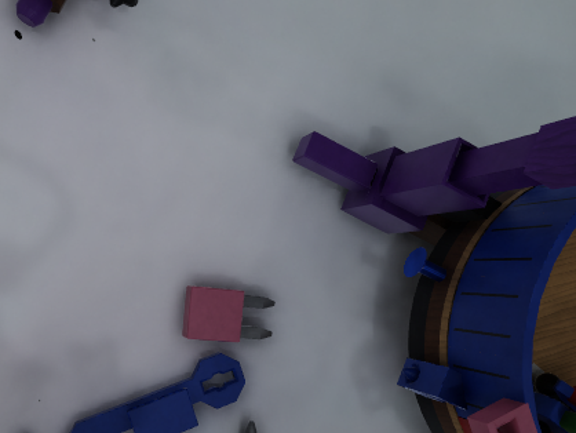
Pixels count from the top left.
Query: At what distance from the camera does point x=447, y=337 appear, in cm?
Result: 33.9
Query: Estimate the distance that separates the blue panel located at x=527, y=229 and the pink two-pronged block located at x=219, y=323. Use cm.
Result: 16.2
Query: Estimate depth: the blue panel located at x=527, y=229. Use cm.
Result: 32.6
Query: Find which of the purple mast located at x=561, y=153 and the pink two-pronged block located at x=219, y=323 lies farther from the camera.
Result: pink two-pronged block
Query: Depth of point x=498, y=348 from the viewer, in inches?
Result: 12.0
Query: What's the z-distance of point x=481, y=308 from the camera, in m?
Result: 0.322
